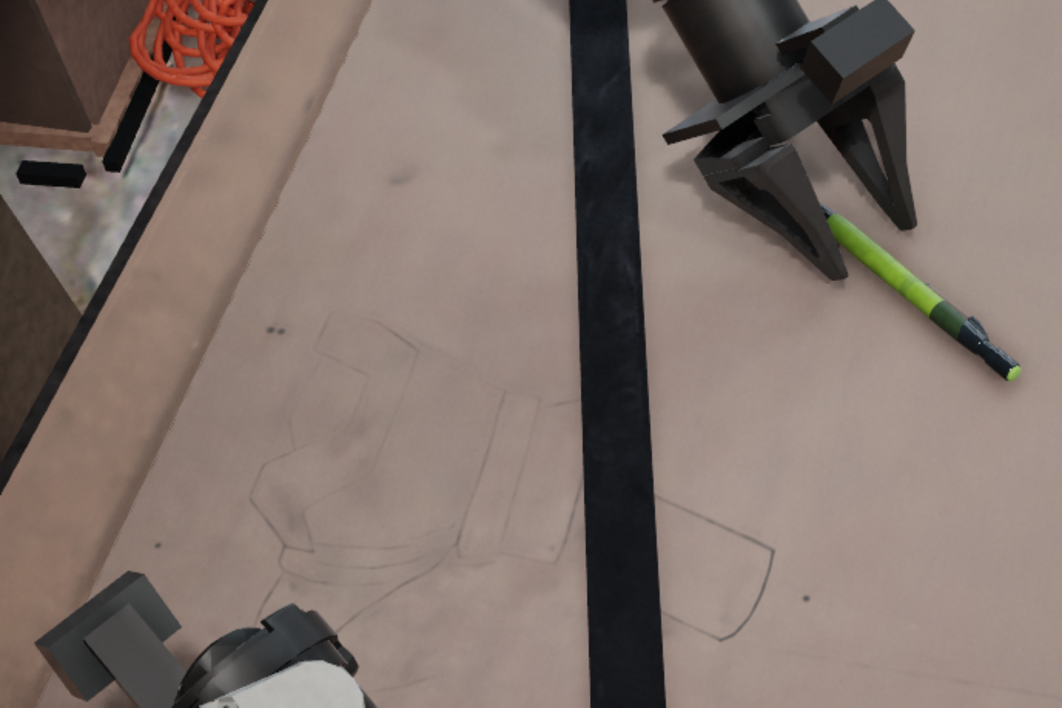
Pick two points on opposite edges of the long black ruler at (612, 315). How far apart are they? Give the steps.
Real size ≈ 3.2 cm
Edges: (578, 317), (644, 314)
Size in the image = √((644 - 578)² + (317 - 314)²) = 66 px
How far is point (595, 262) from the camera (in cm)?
110.5
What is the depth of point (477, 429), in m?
1.045
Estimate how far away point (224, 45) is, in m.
2.452
